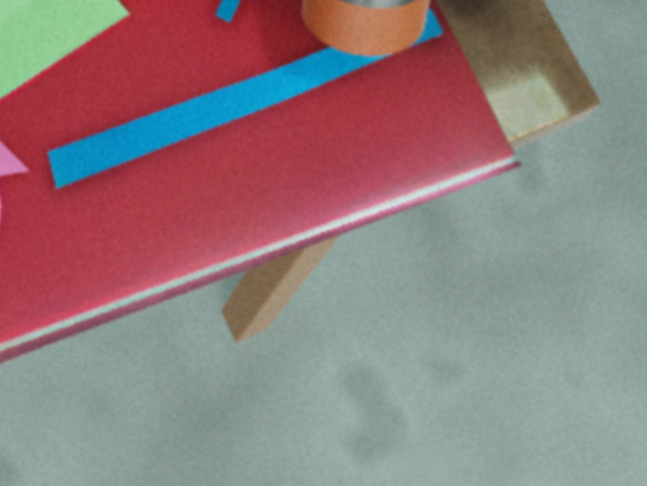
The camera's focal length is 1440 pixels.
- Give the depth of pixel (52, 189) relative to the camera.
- approximately 32.2in
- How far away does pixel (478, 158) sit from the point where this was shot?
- approximately 35.0in
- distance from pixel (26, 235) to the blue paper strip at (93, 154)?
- approximately 2.3in
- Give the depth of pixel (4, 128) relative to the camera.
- approximately 32.4in
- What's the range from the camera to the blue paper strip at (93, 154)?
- approximately 32.4in
